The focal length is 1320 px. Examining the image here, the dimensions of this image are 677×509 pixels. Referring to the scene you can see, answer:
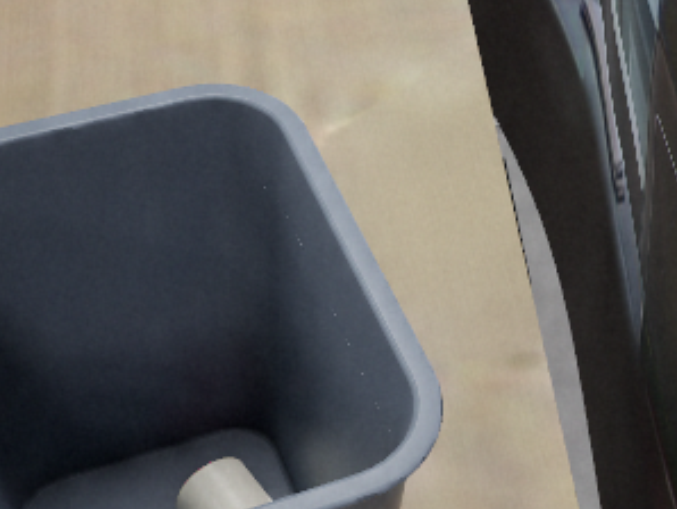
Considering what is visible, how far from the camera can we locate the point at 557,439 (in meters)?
0.779

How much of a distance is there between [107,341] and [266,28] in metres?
0.416

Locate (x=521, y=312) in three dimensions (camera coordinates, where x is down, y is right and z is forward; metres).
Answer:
(0.037, 0.118, 0.847)

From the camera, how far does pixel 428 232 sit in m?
0.896

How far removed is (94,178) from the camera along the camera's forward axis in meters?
0.629

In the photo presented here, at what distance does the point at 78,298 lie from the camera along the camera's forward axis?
67.5 cm

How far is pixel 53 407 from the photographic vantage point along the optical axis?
0.721m

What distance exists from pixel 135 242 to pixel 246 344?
101 mm

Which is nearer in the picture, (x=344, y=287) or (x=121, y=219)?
(x=344, y=287)

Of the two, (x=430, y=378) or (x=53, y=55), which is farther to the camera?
(x=53, y=55)

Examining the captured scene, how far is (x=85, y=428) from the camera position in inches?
29.15

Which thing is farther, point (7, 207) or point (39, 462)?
point (39, 462)

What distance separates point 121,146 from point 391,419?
0.188 metres

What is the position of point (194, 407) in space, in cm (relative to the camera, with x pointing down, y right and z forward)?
(8.8, -8.2, 76.1)

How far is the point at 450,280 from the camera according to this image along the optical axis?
86.6 cm

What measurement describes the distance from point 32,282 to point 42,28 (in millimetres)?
439

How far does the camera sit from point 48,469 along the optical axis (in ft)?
2.466
